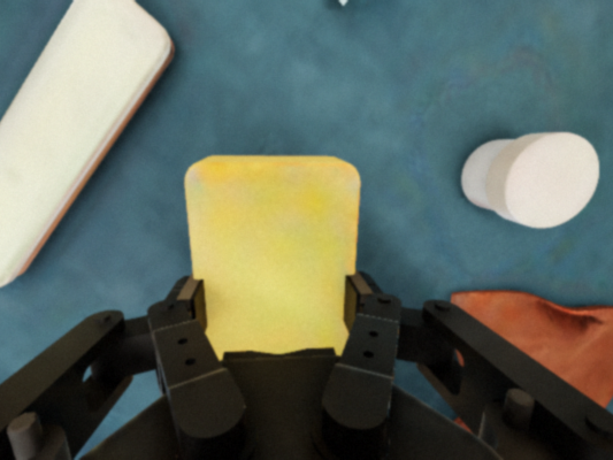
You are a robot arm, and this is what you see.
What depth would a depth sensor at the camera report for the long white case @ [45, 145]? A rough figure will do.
17 cm
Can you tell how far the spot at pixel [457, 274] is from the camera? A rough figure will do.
25 cm
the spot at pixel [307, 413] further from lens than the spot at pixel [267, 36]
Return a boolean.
false
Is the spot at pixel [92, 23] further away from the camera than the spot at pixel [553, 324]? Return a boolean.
false
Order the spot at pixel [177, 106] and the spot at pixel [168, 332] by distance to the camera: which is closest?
the spot at pixel [168, 332]
